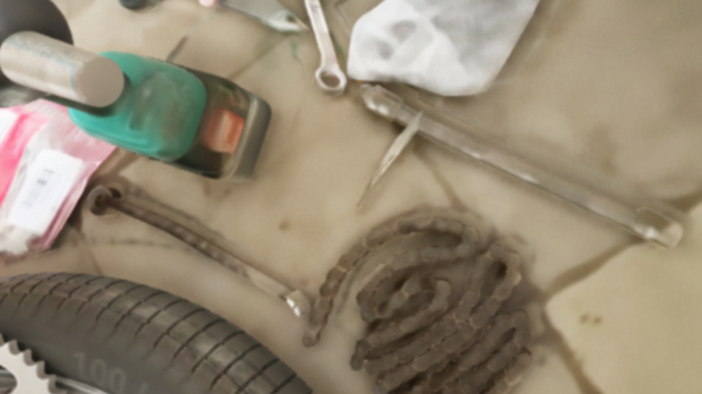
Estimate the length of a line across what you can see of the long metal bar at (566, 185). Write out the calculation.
Real size ≈ 19.1 cm
Endpoints: (422, 119), (679, 238)
Apparent size = √((679 − 422)² + (238 − 119)²) = 283 px
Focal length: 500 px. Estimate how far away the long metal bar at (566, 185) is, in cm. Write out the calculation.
Distance from the camera = focal length × real size ÷ apparent size = 500 × 19.1 ÷ 283 = 33.7 cm
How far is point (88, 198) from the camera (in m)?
0.42
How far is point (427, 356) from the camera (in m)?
0.35
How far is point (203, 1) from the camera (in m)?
0.42
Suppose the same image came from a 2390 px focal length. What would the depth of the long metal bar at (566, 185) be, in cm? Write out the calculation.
Distance from the camera = focal length × real size ÷ apparent size = 2390 × 19.1 ÷ 283 = 161.3 cm
